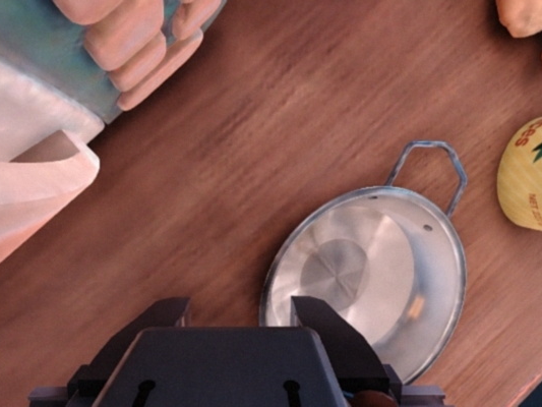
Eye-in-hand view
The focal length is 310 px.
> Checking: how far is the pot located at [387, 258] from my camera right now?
Approximately 16.6 centimetres
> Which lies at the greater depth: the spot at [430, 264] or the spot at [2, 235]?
The spot at [430, 264]
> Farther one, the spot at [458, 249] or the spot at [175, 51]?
The spot at [458, 249]
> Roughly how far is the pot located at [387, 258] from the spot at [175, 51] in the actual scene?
Approximately 13.7 centimetres
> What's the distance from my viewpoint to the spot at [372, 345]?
Approximately 16.3 centimetres
